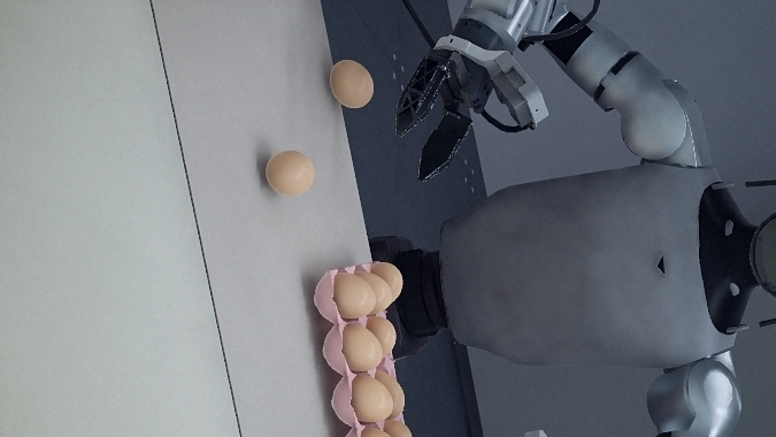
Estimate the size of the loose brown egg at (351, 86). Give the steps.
Real span: about 4.5 cm
Edges: (351, 61), (351, 107)
Span in pixels = 107 - 61 = 46 px
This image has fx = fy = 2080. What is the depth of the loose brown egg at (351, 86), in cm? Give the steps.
Distance = focal length * real span / span in pixels = 2080 * 4.5 / 46 = 203.5 cm
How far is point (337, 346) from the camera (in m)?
1.826
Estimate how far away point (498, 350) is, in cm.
216.4
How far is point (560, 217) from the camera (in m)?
2.105
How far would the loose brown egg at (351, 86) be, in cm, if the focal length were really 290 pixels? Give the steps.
Distance = focal length * real span / span in pixels = 290 * 4.5 / 46 = 28.4 cm
